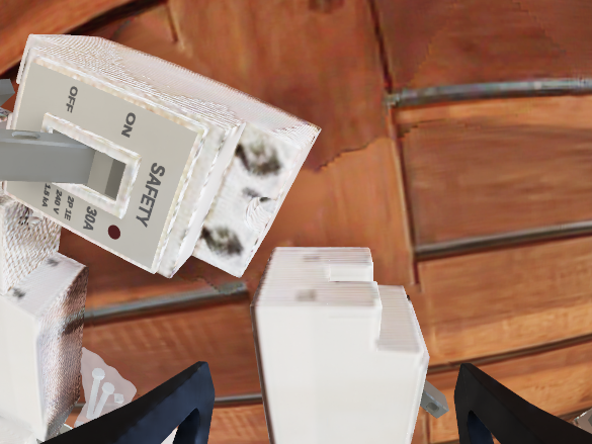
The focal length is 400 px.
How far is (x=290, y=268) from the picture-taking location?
115mm

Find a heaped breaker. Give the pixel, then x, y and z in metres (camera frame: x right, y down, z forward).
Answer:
[19,339], at (-0.099, 0.037, 0.115)

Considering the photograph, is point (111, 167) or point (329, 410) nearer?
point (111, 167)

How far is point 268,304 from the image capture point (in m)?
0.099

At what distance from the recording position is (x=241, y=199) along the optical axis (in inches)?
3.57

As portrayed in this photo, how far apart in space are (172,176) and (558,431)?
0.089 m

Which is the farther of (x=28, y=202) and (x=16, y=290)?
(x=16, y=290)

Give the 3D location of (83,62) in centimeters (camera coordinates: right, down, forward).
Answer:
(-4.6, -3.6, 7.5)

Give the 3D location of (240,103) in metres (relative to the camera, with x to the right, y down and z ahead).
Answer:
(-0.014, -0.030, 0.097)

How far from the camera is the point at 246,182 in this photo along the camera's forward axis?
89 millimetres

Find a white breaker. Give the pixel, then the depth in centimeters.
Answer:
[315, 405], 10.8 centimeters

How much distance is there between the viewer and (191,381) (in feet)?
0.323

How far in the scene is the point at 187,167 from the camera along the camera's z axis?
2.91 inches

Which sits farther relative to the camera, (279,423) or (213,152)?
(279,423)

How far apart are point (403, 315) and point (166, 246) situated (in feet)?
0.231

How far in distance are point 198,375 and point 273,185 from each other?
5.7cm

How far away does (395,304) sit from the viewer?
4.66 inches

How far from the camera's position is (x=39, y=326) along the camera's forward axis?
0.365 ft

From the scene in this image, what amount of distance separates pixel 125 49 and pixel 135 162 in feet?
0.184
